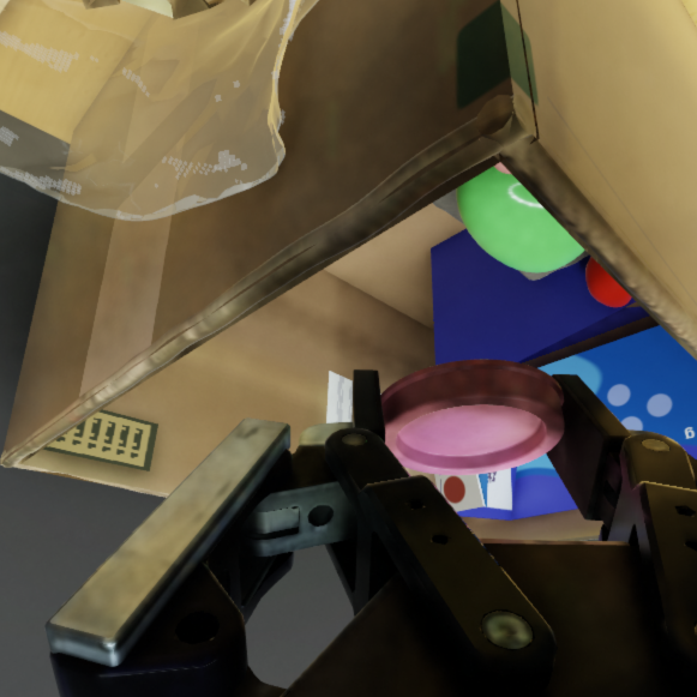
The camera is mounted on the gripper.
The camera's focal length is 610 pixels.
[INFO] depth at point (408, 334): 27.1 in
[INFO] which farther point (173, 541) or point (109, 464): point (109, 464)
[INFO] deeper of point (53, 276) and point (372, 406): point (53, 276)
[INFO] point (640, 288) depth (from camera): 7.1 in
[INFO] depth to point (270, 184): 7.7 in
